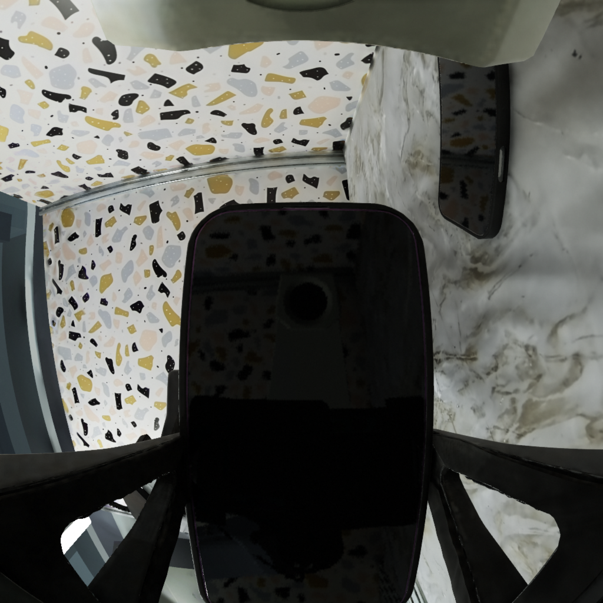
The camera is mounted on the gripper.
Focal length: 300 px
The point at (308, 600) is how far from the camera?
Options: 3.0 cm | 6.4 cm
6.4 cm
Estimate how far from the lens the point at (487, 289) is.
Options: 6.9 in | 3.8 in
6.9 in
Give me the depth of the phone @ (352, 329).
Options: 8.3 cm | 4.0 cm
8.3 cm
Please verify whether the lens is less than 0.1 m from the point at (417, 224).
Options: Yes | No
No
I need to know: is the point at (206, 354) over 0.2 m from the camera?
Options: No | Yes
No
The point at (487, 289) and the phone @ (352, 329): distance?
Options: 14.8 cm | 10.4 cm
14.8 cm
